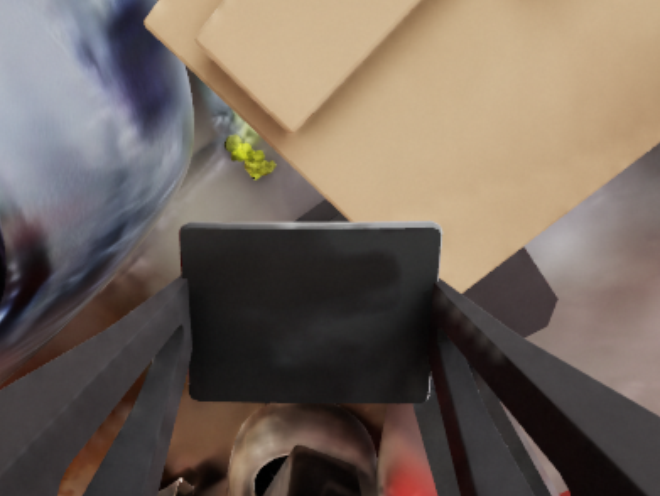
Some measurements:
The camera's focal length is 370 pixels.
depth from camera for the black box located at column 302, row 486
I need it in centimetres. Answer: Roughly 122.7 cm
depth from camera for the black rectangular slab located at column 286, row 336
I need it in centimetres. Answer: Roughly 11.0 cm
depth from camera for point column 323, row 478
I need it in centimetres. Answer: Roughly 128.8 cm
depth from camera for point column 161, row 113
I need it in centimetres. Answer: Roughly 51.0 cm
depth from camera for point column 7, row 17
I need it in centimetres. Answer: Roughly 28.8 cm
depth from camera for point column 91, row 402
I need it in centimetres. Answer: Roughly 6.1 cm
